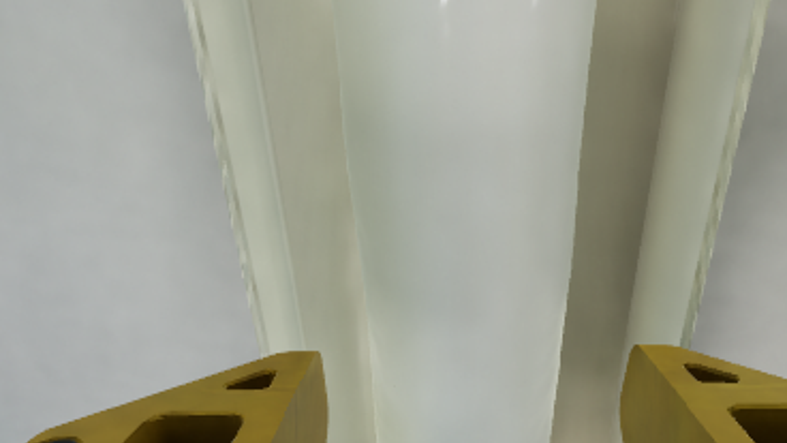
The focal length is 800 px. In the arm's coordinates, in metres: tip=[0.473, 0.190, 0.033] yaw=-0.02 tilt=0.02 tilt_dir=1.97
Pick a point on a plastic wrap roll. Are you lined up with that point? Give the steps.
Plastic wrap roll: pixel (469, 114)
Going straight down, the gripper lands at: (472, 265)
Gap right in the image ≈ -0.002 m
Gap up in the image ≈ 0.028 m
Image right, in the arm's axes = (cos(yaw), sin(yaw)) = (cos(-0.02), sin(-0.02)) = (1.000, -0.020)
Image up, in the arm's axes = (-sin(yaw), cos(yaw)) = (0.020, 1.000)
Move = gap right × image right + gap up × image up = -0.002 × (1.000, -0.020) + 0.028 × (0.020, 1.000) = (-0.001, 0.028) m
Goal = tip + move = (0.473, 0.190) + (-0.001, 0.028) = (0.472, 0.218) m
Length of the move = √((-0.001)² + 0.028²) = 0.028 m
Lined up (within 0.02 m)? 0.028 ≥ 0.02, so no
